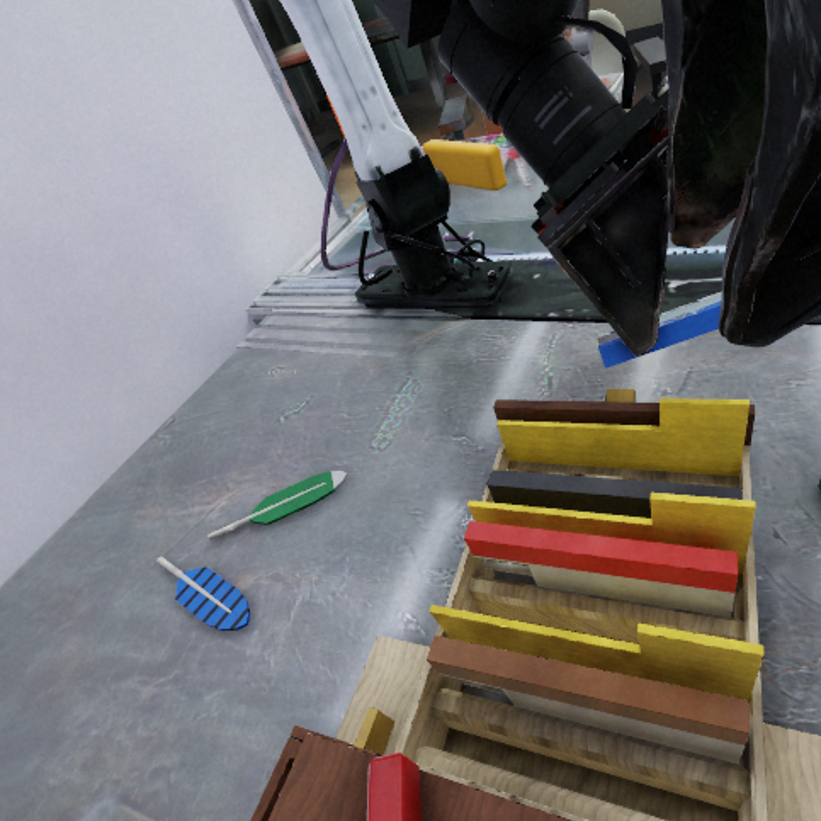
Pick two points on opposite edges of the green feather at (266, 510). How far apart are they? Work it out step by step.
True span ≈ 13.4 cm
Opposite edges: (207, 538), (347, 474)
Span in the image = √((347 − 207)² + (538 − 474)²) = 154 px
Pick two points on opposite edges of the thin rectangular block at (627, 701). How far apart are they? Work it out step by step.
True span ≈ 13.9 cm
Opposite edges: (428, 651), (749, 733)
Span in the image = √((749 − 428)² + (733 − 651)²) = 331 px
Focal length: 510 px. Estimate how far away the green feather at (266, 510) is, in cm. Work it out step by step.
Depth = focal length × true span / span in the image = 510 × 13.4 / 154 = 44.4 cm
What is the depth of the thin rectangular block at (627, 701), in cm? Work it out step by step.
Depth = focal length × true span / span in the image = 510 × 13.9 / 331 = 21.4 cm
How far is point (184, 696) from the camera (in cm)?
35.8
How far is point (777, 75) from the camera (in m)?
0.075
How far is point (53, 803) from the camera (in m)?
0.331
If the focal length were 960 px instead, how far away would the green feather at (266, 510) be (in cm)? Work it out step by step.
Depth = focal length × true span / span in the image = 960 × 13.4 / 154 = 83.5 cm
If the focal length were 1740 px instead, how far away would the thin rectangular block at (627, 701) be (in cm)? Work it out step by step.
Depth = focal length × true span / span in the image = 1740 × 13.9 / 331 = 73.1 cm
